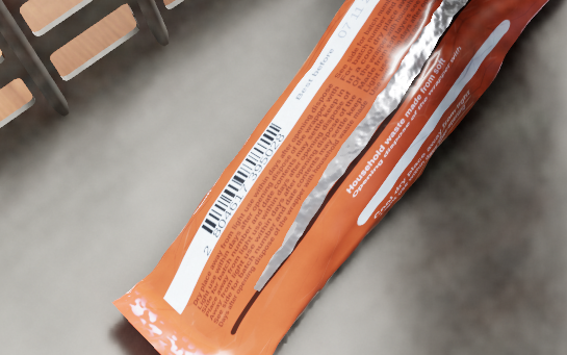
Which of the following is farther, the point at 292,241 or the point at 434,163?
the point at 434,163

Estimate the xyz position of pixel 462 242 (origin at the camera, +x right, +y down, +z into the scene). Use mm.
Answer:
(49, 18, 296)

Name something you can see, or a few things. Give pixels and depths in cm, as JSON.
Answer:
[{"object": "orange snack wrapper", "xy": [251, 258], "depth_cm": 28.5}]

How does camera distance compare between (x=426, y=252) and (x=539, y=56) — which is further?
(x=539, y=56)

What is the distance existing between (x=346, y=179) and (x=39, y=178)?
94mm

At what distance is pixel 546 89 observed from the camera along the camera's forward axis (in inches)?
12.29

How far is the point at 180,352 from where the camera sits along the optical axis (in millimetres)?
280

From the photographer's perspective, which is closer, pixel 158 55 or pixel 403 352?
pixel 403 352

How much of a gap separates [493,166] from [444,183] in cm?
1.5

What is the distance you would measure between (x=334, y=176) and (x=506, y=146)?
0.05 m

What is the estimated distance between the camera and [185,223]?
30.7 centimetres

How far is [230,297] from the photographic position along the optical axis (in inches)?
11.17

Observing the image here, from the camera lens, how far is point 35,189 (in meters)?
0.32

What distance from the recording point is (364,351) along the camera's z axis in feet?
0.94

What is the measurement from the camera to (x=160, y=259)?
11.56 inches

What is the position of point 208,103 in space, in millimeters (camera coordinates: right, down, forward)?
(-23, -22, 321)

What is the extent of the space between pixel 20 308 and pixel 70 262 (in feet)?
0.06

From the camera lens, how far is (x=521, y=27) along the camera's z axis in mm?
311
